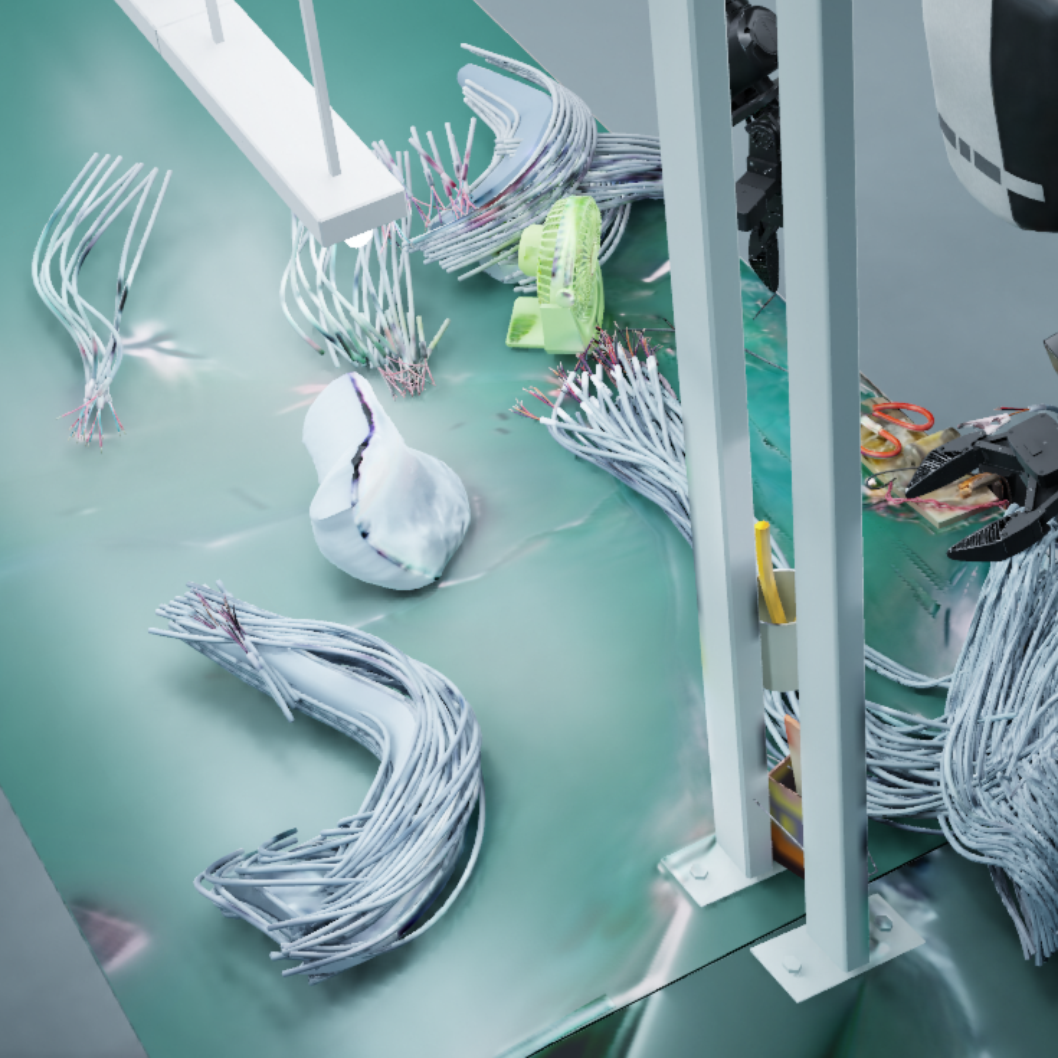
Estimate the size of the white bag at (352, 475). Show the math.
Physical size ≈ 22.7 cm
Edges: (303, 424), (443, 570)
Size in the image = sqrt((443 - 303)^2 + (570 - 424)^2) = 202 px
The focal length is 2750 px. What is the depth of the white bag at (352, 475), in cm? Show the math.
Distance = focal length * physical size / size in the image = 2750 * 22.7 / 202 = 309.0 cm
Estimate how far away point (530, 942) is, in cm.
265.8
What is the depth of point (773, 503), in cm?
308.9
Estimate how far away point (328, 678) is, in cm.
282.0
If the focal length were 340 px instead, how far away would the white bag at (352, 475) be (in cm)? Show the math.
Distance = focal length * physical size / size in the image = 340 * 22.7 / 202 = 38.2 cm
